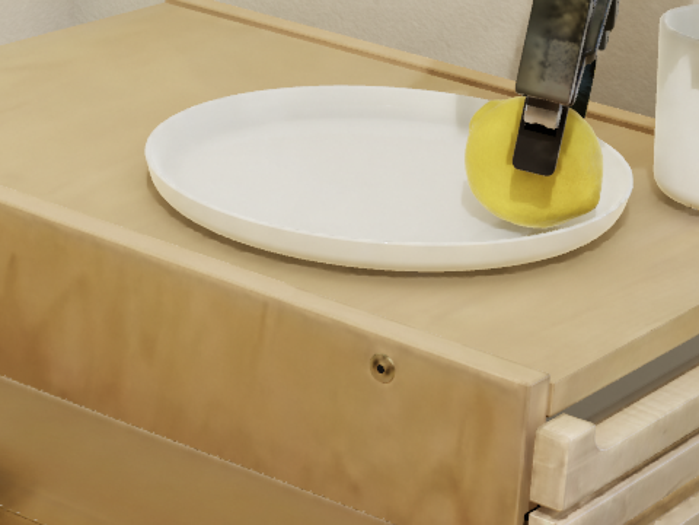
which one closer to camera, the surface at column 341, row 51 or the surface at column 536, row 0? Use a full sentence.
Between the surface at column 536, row 0 and the surface at column 341, row 51, the nearer to the camera turns out to be the surface at column 536, row 0.
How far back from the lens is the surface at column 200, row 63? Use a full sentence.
By my estimate, the surface at column 200, row 63 is 1.5 meters from the camera.
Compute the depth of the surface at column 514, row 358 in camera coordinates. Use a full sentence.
The z-distance from the camera to the surface at column 514, row 358 is 1.1 meters.
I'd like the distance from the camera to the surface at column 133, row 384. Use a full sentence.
The distance between the lens and the surface at column 133, row 384 is 1.2 meters.
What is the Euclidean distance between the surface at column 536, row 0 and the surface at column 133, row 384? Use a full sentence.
The direct distance between the surface at column 536, row 0 and the surface at column 133, row 384 works out to 0.3 meters.
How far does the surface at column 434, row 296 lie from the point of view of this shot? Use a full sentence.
The estimated depth of the surface at column 434, row 296 from the camera is 1.2 meters.
